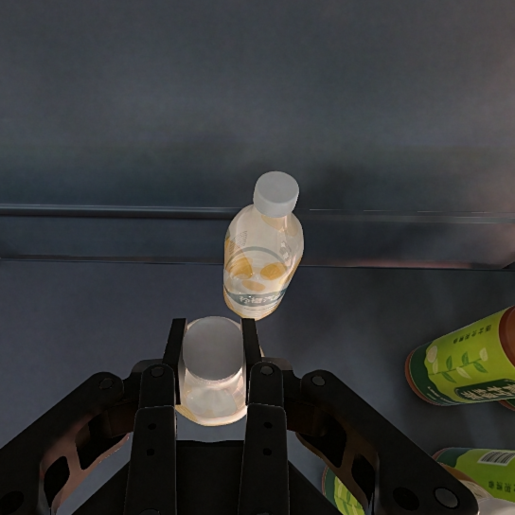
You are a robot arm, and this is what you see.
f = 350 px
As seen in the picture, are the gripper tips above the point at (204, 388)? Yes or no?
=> Yes.
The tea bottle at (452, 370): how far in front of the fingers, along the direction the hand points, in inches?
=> 3.7 inches or so.
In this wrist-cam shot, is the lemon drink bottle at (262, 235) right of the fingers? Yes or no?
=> Yes.
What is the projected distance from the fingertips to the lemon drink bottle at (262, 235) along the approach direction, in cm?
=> About 9.8 centimetres, forward only.
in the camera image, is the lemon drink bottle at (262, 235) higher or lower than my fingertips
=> In the camera image, the lemon drink bottle at (262, 235) appears higher than the fingertips.
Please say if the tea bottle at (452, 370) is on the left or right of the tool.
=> Looks like right.
